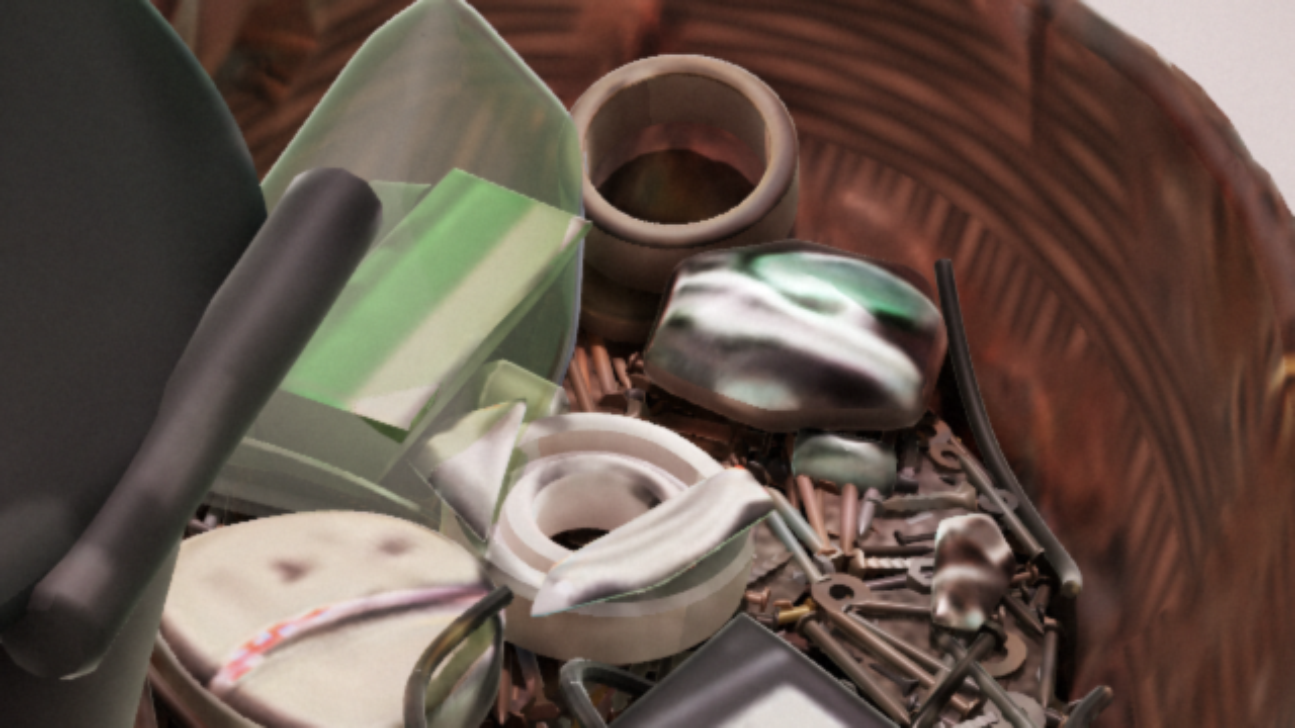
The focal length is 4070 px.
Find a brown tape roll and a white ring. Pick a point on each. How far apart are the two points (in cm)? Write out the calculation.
Brown tape roll: pixel (771, 124), depth ≈ 72.3 cm
White ring: pixel (571, 478), depth ≈ 67.4 cm
Gap in the image plane ≈ 7.1 cm
Depth gap = 72.3 − 67.4 = 4.9 cm
Straight-line distance = √(gap in the image plane² + depth gap²) = √(7.1² + 4.9²) = 8.6 cm
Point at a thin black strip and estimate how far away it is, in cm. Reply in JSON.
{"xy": [972, 399], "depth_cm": 71.4}
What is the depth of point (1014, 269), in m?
0.725
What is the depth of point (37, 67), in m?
0.353
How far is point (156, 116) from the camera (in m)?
0.353
